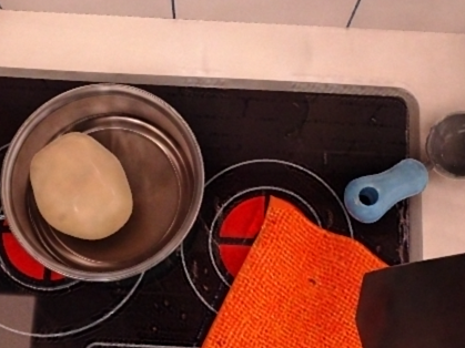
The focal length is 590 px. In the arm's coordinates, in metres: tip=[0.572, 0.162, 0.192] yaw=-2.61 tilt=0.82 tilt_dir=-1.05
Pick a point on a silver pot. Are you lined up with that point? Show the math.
Silver pot: pixel (129, 126)
Where the gripper would land, going straight down: (190, 331)
Offset right in the picture ≈ -0.033 m
Offset up in the picture ≈ 0.109 m
Picture right, in the arm's axes = (cos(yaw), sin(yaw)) = (cos(-2.61), sin(-2.61)) = (-0.862, -0.507)
Picture up, in the arm's axes = (-sin(yaw), cos(yaw)) = (0.507, -0.862)
Move = offset right × picture right + offset up × picture up = -0.033 × (-0.862, -0.507) + 0.109 × (0.507, -0.862) = (0.084, -0.077) m
Target = tip + move = (0.572, 0.162) + (0.084, -0.077) = (0.656, 0.085) m
Length of the move = √(0.084² + (-0.077)²) = 0.114 m
Lined up (within 0.02 m)? 0.114 ≥ 0.02, so no
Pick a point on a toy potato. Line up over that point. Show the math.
Toy potato: pixel (89, 177)
Where the gripper would land, going straight down: (190, 331)
Offset right in the picture ≈ -0.046 m
Offset up in the picture ≈ 0.069 m
Picture right, in the arm's axes = (cos(yaw), sin(yaw)) = (cos(-2.61), sin(-2.61)) = (-0.862, -0.507)
Picture up, in the arm's axes = (-sin(yaw), cos(yaw)) = (0.507, -0.862)
Move = offset right × picture right + offset up × picture up = -0.046 × (-0.862, -0.507) + 0.069 × (0.507, -0.862) = (0.075, -0.036) m
Target = tip + move = (0.572, 0.162) + (0.075, -0.036) = (0.647, 0.126) m
Length of the move = √(0.075² + (-0.036)²) = 0.083 m
Lined up before moving (within 0.02 m)? 0.083 ≥ 0.02, so no
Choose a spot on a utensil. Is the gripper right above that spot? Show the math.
Utensil: pixel (464, 146)
Where the gripper would land, going straight down: (190, 331)
Offset right in the picture ≈ 0.149 m
Offset up in the picture ≈ 0.099 m
Picture right, in the arm's axes = (cos(yaw), sin(yaw)) = (cos(-2.61), sin(-2.61)) = (-0.862, -0.507)
Picture up, in the arm's axes = (-sin(yaw), cos(yaw)) = (0.507, -0.862)
Move = offset right × picture right + offset up × picture up = 0.149 × (-0.862, -0.507) + 0.099 × (0.507, -0.862) = (-0.078, -0.161) m
Target = tip + move = (0.572, 0.162) + (-0.078, -0.161) = (0.494, 0.001) m
Length of the move = √((-0.078)² + (-0.161)²) = 0.179 m
Lined up (within 0.02 m)? 0.179 ≥ 0.02, so no
